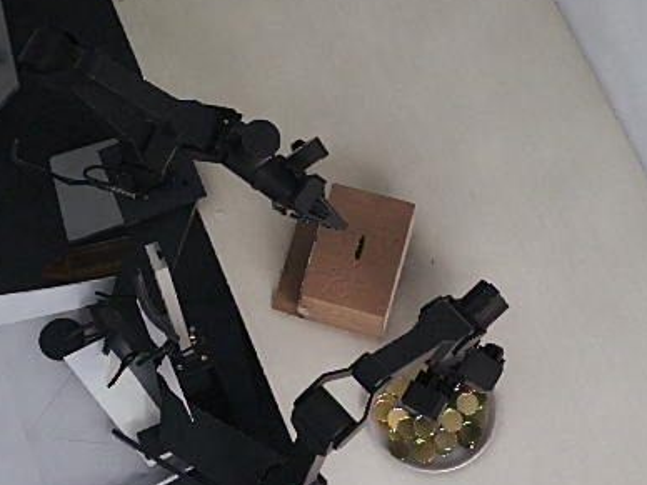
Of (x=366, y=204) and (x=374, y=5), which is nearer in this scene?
(x=366, y=204)

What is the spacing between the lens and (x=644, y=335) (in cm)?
247.3

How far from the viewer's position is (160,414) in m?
2.424

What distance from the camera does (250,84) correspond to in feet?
8.640

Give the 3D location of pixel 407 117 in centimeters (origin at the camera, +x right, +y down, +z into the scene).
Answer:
(13.9, -20.7, 260.7)

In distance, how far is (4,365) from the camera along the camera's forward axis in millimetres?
2504

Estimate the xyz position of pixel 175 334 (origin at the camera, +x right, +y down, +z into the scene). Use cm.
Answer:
(-21.3, 13.2, 226.3)

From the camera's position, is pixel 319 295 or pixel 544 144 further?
pixel 544 144

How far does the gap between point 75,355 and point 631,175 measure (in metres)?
0.942

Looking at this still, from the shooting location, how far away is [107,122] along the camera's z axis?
7.705 ft

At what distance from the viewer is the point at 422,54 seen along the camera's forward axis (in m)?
2.645

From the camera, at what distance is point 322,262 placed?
2414 millimetres

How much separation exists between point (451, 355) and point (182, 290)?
1.203 metres

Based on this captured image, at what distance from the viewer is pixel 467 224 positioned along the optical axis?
2542 millimetres

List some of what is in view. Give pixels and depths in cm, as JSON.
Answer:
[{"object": "brown cardboard box", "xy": [336, 277], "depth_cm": 240.6}, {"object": "light grey plate", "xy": [431, 465], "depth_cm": 240.3}]

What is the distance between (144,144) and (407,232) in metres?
0.427

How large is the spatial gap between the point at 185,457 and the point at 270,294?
29.8 centimetres

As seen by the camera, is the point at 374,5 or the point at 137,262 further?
the point at 374,5
